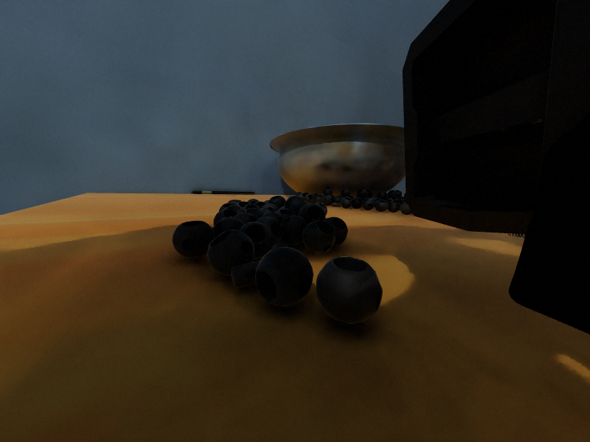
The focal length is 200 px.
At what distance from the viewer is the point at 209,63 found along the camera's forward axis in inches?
17.17

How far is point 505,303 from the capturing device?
0.072 metres

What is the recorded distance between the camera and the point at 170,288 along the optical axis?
0.229 ft

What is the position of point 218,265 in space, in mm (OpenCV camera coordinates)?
(-28, 16, 74)

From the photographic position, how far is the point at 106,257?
0.093m

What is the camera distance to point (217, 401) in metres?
0.035

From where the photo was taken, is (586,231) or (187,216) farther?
(187,216)

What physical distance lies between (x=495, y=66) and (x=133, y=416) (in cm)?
11.9

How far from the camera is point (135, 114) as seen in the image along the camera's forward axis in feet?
1.277

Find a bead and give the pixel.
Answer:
(279, 275)

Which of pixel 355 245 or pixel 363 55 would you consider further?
pixel 363 55

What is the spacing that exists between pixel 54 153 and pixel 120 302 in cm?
47.5

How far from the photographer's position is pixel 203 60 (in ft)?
1.411

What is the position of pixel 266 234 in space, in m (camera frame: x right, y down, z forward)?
(-0.013, 0.006, 0.093)

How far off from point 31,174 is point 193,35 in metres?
0.385

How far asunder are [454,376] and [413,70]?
0.091m

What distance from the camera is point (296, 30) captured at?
521 millimetres

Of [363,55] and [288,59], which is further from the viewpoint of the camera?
[363,55]
